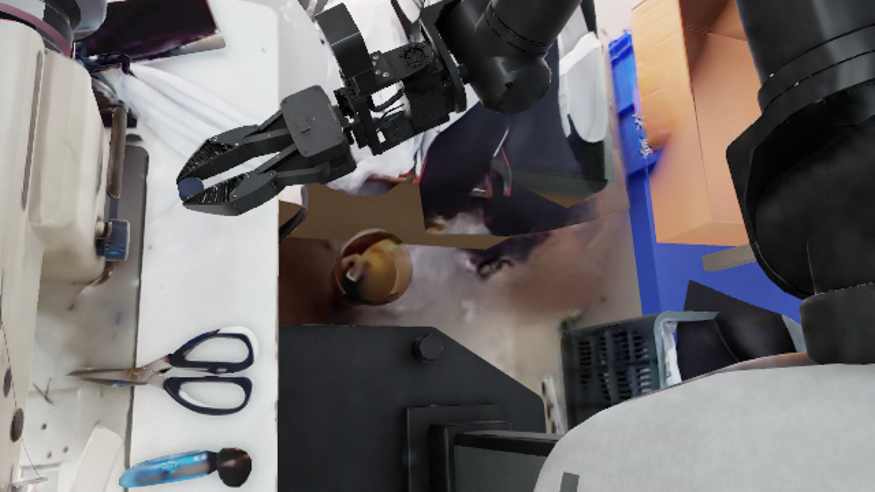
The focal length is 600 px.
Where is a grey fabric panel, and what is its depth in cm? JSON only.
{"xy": [577, 123], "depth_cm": 124.3}
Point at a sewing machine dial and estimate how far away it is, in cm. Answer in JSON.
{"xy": [114, 249], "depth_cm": 54.9}
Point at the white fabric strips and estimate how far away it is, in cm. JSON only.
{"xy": [141, 94], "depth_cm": 62.4}
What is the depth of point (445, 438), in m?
1.123
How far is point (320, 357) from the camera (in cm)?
117.2
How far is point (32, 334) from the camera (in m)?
0.440
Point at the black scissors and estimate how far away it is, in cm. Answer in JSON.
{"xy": [152, 371], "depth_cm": 59.3}
